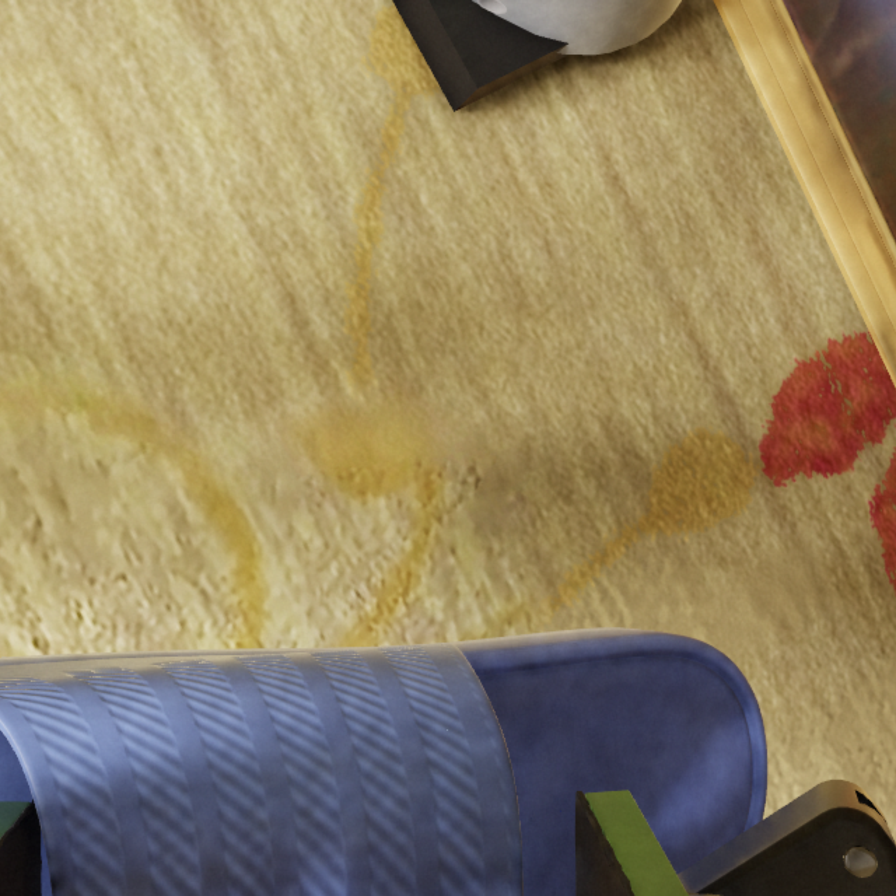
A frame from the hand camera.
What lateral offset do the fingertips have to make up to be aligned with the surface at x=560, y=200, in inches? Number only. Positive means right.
4.1
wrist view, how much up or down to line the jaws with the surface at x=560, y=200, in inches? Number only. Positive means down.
-6.9
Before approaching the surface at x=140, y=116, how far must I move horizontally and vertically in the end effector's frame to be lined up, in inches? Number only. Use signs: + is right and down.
(-2.6, -7.7)
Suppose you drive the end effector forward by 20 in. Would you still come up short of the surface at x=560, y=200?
no
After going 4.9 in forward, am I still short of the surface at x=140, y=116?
yes
